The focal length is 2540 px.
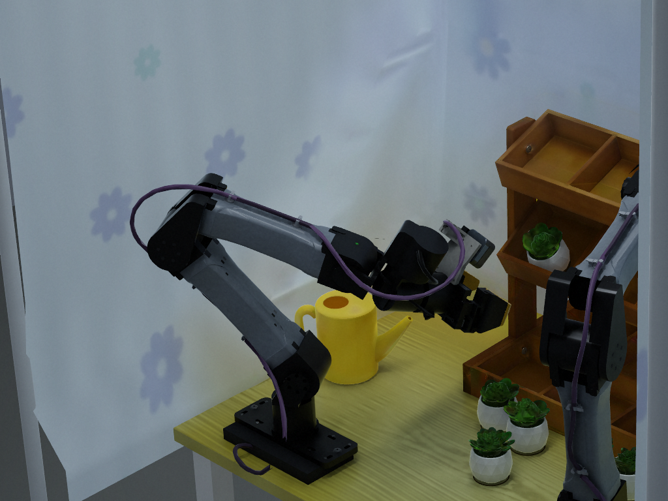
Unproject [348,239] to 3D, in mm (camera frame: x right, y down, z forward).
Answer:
(19, -16, 3521)

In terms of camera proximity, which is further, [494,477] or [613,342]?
[494,477]

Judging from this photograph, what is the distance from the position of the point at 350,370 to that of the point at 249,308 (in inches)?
11.76

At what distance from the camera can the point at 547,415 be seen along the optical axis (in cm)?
368.9

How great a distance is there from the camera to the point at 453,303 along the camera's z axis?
11.653 feet

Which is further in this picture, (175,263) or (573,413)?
(175,263)

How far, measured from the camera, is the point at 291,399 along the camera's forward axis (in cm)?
360.9

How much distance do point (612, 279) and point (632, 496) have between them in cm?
52.8

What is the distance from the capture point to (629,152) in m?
3.635

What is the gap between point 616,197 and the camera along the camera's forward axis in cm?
360.1

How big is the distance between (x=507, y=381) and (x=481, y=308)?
0.200m

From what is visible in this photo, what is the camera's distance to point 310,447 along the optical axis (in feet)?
11.945

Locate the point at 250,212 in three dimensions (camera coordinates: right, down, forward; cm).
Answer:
(-11.5, -5.3, 351.4)

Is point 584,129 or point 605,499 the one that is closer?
point 605,499

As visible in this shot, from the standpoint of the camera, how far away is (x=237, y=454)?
3.622m

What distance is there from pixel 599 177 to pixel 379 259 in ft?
1.147

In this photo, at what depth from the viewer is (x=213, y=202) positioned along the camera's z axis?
3.505m
